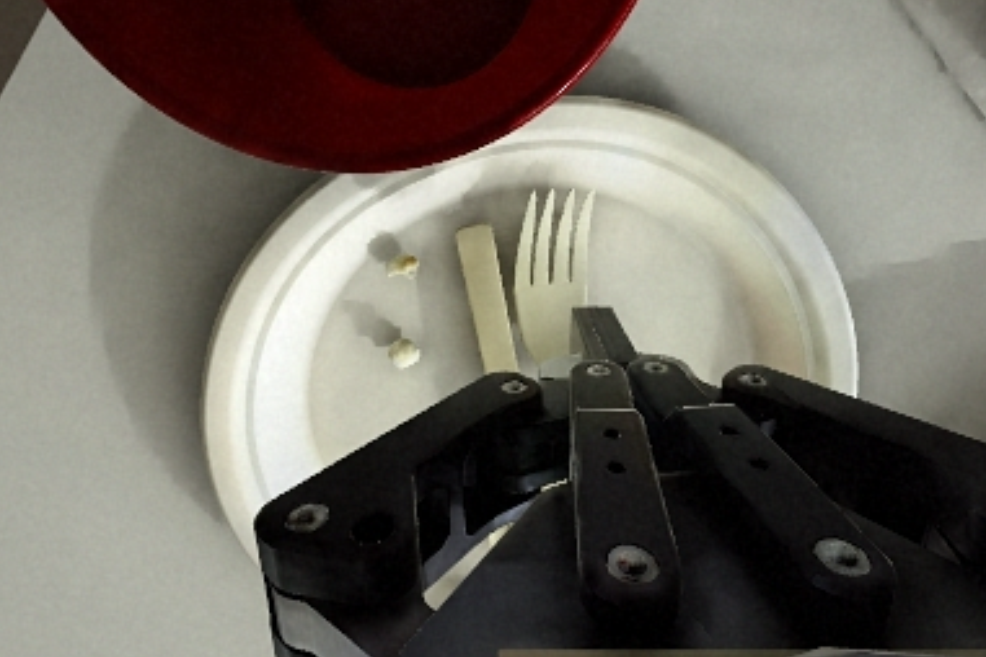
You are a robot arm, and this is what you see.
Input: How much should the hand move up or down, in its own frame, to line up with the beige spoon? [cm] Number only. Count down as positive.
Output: 1
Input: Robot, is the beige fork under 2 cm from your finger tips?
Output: no
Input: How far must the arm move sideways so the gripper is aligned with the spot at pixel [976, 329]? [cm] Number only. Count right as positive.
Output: 15
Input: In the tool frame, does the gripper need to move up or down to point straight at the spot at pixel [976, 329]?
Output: down
